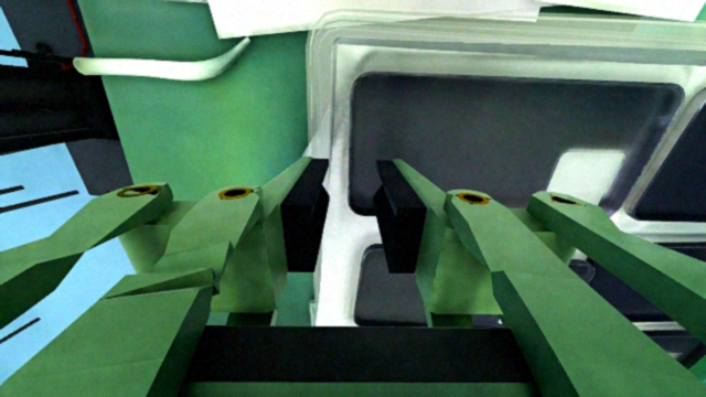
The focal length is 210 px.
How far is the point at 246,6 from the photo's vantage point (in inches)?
5.14

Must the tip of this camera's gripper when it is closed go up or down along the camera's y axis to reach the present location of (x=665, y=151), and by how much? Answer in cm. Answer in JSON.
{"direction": "up", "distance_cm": 1.9}

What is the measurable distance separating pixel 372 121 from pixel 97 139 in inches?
33.50

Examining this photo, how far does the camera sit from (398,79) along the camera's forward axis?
0.111 m

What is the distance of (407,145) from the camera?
0.409 feet

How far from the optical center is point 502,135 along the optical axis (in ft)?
0.402

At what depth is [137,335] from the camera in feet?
0.056

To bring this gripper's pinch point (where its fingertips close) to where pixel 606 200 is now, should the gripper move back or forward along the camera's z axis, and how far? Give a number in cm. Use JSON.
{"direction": "forward", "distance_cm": 3.8}

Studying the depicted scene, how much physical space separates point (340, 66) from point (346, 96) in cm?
1.4

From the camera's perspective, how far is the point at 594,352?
0.67 inches

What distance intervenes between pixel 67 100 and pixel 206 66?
660 millimetres

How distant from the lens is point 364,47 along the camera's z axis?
4.18 inches

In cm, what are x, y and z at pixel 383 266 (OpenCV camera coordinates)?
(2.2, 4.9, 15.7)

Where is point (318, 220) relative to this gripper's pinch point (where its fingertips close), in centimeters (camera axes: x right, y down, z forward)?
(-1.2, 1.5, -2.3)

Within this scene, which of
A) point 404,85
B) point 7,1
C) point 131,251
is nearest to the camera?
point 131,251

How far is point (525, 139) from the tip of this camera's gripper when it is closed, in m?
0.106

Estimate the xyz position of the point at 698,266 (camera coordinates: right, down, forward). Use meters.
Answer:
(0.044, 0.009, 0.027)

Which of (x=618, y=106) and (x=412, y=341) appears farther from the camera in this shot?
(x=618, y=106)

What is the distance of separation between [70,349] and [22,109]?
2.365ft

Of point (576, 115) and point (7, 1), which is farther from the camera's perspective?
point (7, 1)

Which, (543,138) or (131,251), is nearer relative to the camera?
(131,251)

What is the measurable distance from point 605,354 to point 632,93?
0.175 meters

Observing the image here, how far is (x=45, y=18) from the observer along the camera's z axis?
473 mm

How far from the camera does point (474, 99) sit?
0.377ft

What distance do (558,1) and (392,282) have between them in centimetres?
21.0

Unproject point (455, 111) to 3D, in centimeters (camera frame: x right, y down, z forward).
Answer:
(5.6, -4.7, 11.7)

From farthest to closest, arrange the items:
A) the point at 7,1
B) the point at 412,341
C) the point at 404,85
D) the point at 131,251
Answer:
the point at 7,1, the point at 404,85, the point at 131,251, the point at 412,341
